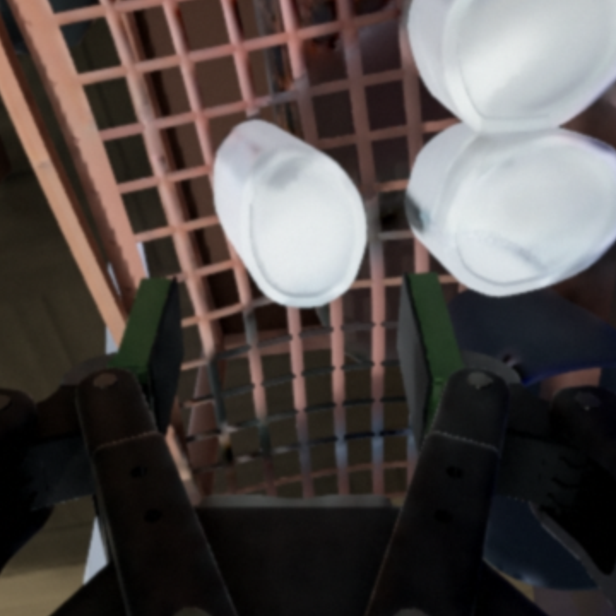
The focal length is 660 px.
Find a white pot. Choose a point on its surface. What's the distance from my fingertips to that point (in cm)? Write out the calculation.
Where the fingertips would meet: at (288, 311), depth ≈ 17.4 cm
White pot: at (284, 207), depth ≈ 20.9 cm
Ahead = object depth - fingertip depth = 20.9 - 17.4 = 3.5 cm
Right of the fingertips ≈ 0.0 cm
Down from the fingertips ≈ -2.9 cm
Straight-line distance = sqrt(ahead^2 + right^2 + down^2) = sqrt(3.5^2 + 0.0^2 + (-2.9)^2) = 4.5 cm
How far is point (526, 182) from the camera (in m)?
0.21
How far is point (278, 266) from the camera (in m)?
0.22
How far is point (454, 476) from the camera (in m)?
0.10
